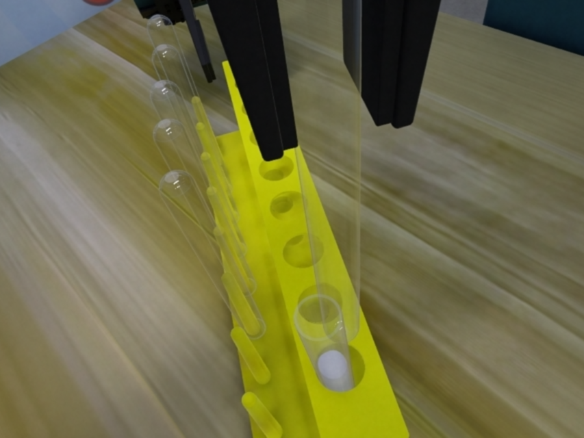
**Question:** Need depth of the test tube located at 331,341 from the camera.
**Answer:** ~13.2 cm.

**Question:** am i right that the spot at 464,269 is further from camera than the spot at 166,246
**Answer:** No.

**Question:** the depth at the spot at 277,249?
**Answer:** ~23.5 cm.

